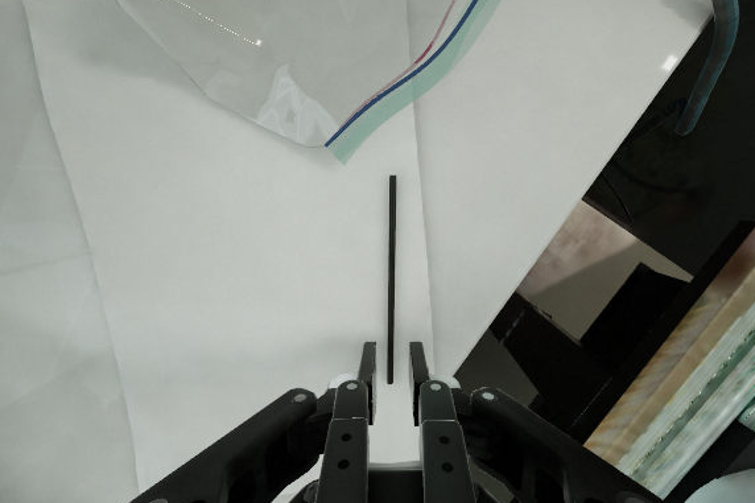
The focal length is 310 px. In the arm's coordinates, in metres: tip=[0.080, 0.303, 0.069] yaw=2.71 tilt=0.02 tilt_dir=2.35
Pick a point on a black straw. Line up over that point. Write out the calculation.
Black straw: at (391, 193)
Going straight down, the gripper lands at: (391, 344)
Offset right in the picture ≈ 0.000 m
Offset up in the picture ≈ 0.086 m
Picture right, in the arm's axes = (cos(yaw), sin(yaw)) = (cos(2.71), sin(2.71)) = (-0.908, 0.418)
Picture up, in the arm's axes = (-sin(yaw), cos(yaw)) = (-0.418, -0.908)
Move = offset right × picture right + offset up × picture up = 0.000 × (-0.908, 0.418) + 0.086 × (-0.418, -0.908) = (-0.036, -0.078) m
New position = tip + move = (0.080, 0.303) + (-0.036, -0.078) = (0.044, 0.225) m
Length of the move = √((-0.036)² + (-0.078)²) = 0.086 m
Lined up to begin with (within 0.02 m)? 0.086 ≥ 0.02, so no
